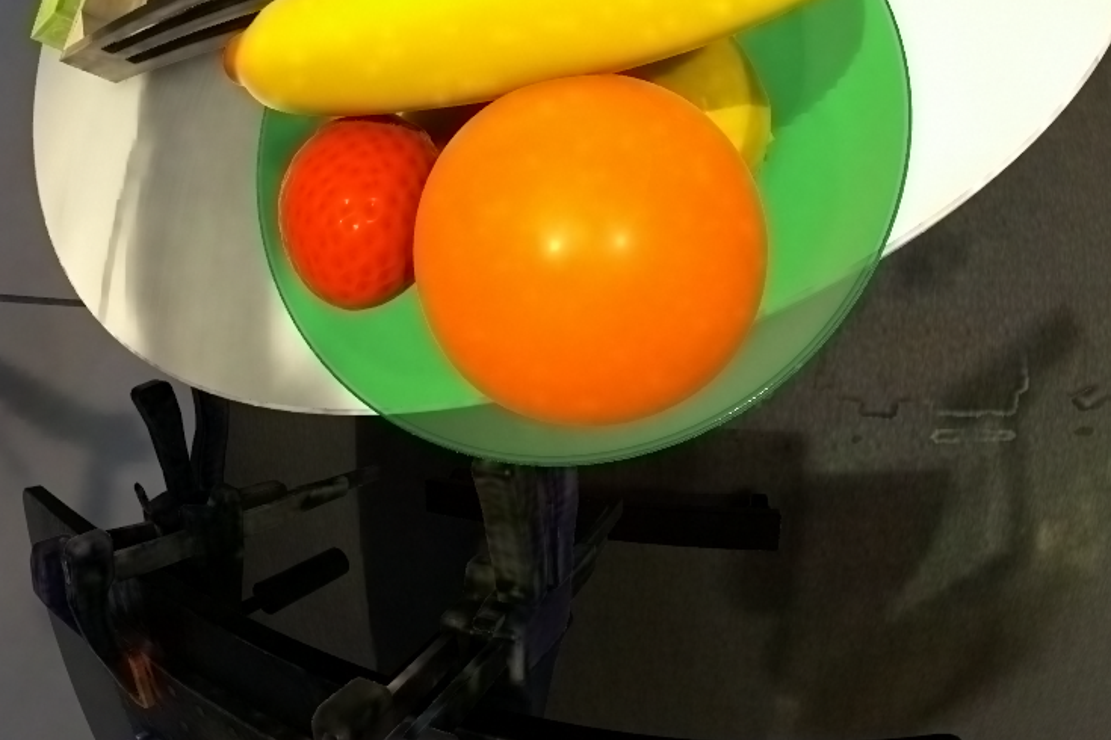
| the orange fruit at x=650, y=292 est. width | 6.1 cm |
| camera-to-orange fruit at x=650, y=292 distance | 8.1 cm |
